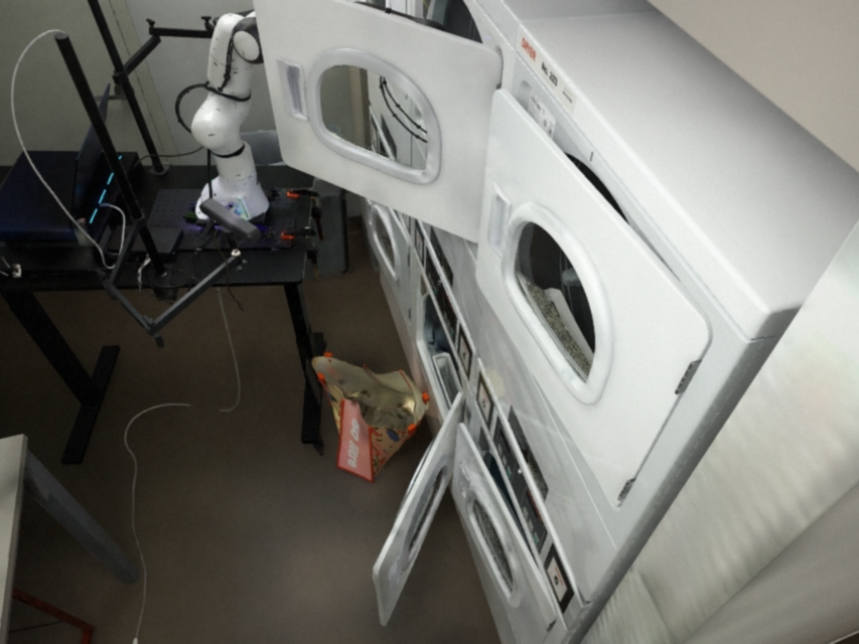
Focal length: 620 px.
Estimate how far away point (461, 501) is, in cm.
205.2
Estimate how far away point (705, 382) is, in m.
0.73
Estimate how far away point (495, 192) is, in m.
1.13
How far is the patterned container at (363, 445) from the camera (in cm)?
258.0
